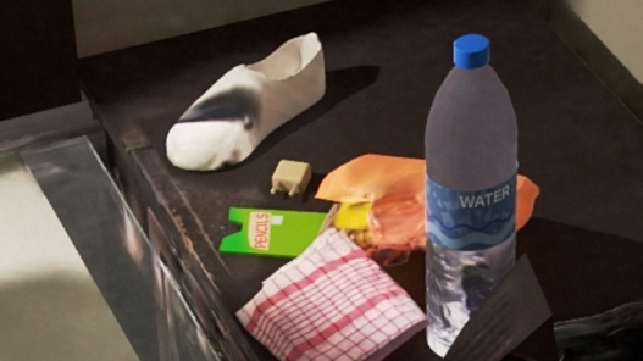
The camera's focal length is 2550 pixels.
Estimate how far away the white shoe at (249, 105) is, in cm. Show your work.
Actual size ≈ 7.5 cm
Endpoints: (225, 74), (270, 132)
Size in pixels = √((270 - 225)² + (132 - 74)²) = 73 px
Distance from the camera = focal length · actual size / size in pixels = 2550 · 7.5 / 73 = 262.0 cm
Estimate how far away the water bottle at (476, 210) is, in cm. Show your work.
Actual size ≈ 7.9 cm
Endpoints: (424, 210), (515, 210)
Size in pixels = 515 - 424 = 91 px
Distance from the camera = focal length · actual size / size in pixels = 2550 · 7.9 / 91 = 221.4 cm
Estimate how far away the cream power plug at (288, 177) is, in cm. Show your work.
Actual size ≈ 3.5 cm
Endpoints: (273, 176), (308, 180)
Size in pixels = √((308 - 273)² + (180 - 176)²) = 35 px
Distance from the camera = focal length · actual size / size in pixels = 2550 · 3.5 / 35 = 255.0 cm
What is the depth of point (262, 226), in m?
2.476
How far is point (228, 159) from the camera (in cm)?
255.9
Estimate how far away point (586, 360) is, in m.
2.272
